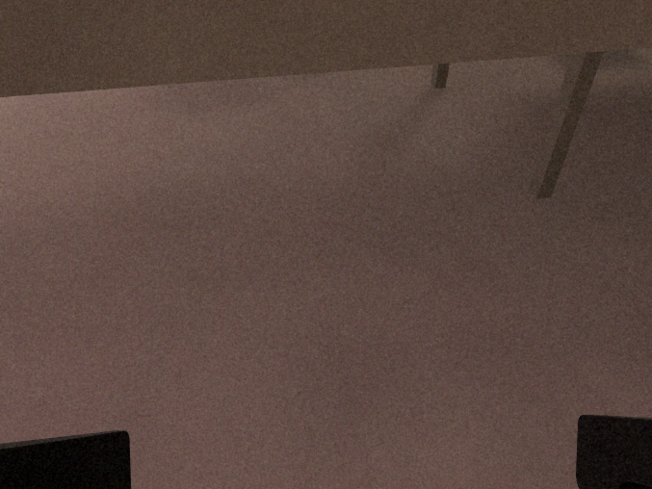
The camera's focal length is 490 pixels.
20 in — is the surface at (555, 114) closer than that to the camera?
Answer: No.
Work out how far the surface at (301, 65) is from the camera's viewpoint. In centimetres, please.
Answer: 15.6
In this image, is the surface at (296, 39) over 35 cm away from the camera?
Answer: No.
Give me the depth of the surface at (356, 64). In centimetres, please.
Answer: 15.9
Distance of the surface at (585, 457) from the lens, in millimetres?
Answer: 93
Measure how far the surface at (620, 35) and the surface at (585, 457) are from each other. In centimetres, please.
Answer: 14.7
